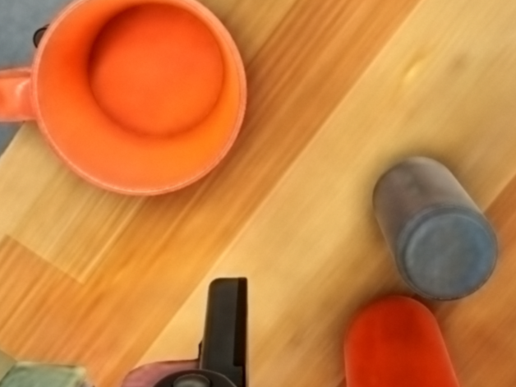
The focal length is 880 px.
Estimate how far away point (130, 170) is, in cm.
25.5
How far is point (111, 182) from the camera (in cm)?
24.4
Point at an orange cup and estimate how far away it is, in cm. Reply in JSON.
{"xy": [93, 71], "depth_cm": 27.5}
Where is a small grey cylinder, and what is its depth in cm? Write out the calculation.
Location: (452, 232)
Opposite edges: (392, 258), (471, 199)
Apparent size = sqrt((471 - 392)**2 + (258 - 199)**2) = 99 px
Actual size ~ 2.8 cm
Depth = focal length * actual size / apparent size = 880 * 2.8 / 99 = 24.9 cm
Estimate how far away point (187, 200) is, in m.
0.288
